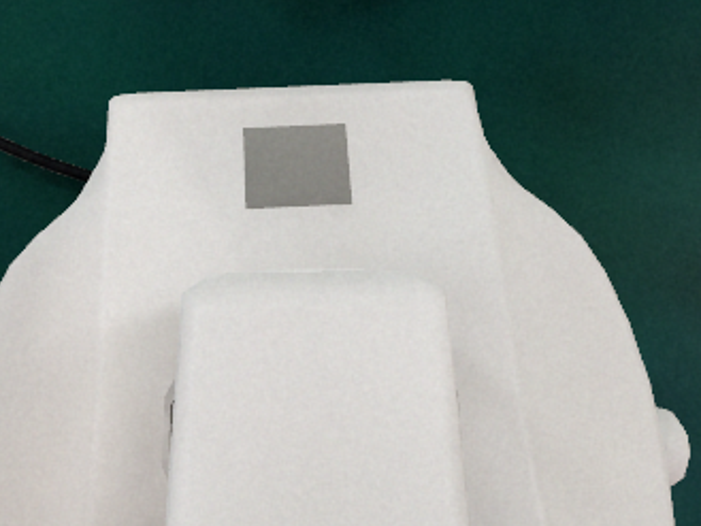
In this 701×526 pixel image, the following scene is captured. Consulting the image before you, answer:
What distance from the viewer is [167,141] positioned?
0.483ft

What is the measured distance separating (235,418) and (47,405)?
0.052 m

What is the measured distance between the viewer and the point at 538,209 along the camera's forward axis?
152 mm

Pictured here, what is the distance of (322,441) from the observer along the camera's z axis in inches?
3.72

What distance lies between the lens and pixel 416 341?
9.9 cm

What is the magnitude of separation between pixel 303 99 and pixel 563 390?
6.2 cm

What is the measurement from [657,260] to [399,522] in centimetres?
25.6

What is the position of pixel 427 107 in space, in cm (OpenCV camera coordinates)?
(1.3, -2.6, 15.2)

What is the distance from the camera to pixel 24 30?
12.89 inches

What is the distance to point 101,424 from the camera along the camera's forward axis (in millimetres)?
129

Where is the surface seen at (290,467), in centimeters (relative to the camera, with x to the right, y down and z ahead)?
(-0.6, 2.0, 9.3)

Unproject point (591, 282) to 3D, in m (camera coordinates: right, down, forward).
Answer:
(0.039, 0.003, 0.153)

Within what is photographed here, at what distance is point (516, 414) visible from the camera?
0.133 meters

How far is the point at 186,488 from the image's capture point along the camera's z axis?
0.303 feet

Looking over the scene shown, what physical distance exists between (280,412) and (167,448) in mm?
38

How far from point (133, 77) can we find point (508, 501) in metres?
0.242

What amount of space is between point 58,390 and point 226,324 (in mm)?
48

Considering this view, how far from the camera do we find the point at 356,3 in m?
0.331
